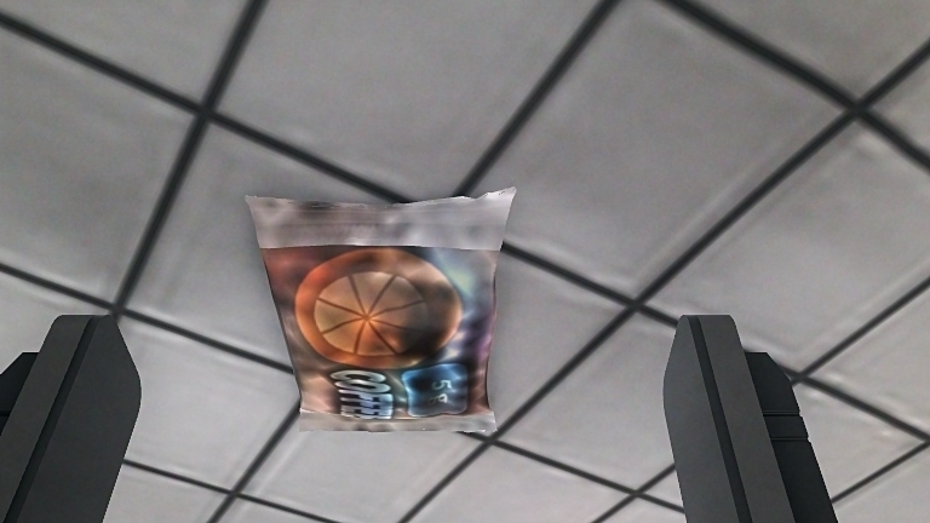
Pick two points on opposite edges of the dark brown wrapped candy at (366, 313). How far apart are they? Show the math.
Real size ≈ 3.6 cm
Edges: (278, 316), (496, 309)
Size in pixels = √((496 − 278)² + (316 − 309)²) = 218 px
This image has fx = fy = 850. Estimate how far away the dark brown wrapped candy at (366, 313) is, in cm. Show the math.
Distance from the camera = focal length × real size / size in pixels = 850 × 3.6 / 218 = 14.0 cm
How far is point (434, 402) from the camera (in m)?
0.16
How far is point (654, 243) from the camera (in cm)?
13.7
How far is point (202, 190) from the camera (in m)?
0.13
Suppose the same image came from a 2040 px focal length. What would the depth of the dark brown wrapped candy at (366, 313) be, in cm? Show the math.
Distance from the camera = focal length × real size / size in pixels = 2040 × 3.6 / 218 = 33.7 cm
